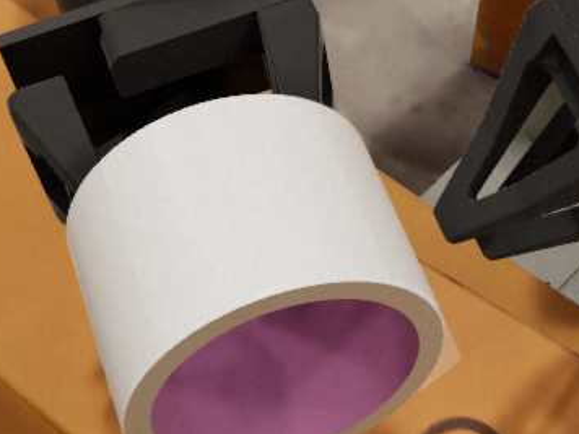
the tape at (212,179) z distance from camera	0.433 m.
additional distance point (381,109) beyond point (65,15)	1.218 m.
point (345,78) range from camera	1.756 m.
